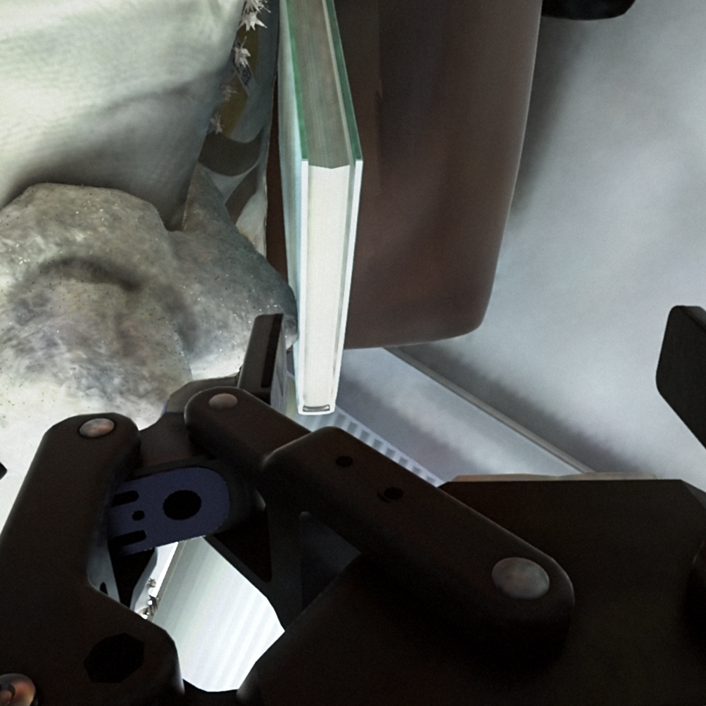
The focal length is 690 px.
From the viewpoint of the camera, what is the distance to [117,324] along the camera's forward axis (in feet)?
0.787

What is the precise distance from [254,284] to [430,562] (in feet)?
0.785

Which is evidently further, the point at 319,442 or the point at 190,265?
the point at 190,265

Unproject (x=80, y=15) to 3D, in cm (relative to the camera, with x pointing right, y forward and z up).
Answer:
(-9.4, 23.8, 11.6)

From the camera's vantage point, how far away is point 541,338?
2.804 ft

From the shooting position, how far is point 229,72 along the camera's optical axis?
0.376 metres

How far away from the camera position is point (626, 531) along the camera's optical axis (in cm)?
8.7

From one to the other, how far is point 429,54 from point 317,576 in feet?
1.412

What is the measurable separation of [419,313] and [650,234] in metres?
0.301

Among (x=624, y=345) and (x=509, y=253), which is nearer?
(x=624, y=345)

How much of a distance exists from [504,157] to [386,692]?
1.824ft

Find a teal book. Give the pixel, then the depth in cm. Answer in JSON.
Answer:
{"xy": [315, 249], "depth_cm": 27.6}

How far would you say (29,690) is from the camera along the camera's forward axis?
6.3cm

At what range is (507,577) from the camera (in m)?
0.071

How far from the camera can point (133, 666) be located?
7.2cm

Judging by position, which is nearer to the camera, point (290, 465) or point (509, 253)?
point (290, 465)

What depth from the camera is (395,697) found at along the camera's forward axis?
0.067 meters

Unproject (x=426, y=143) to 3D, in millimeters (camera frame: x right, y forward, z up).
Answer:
(54, 512, 155)
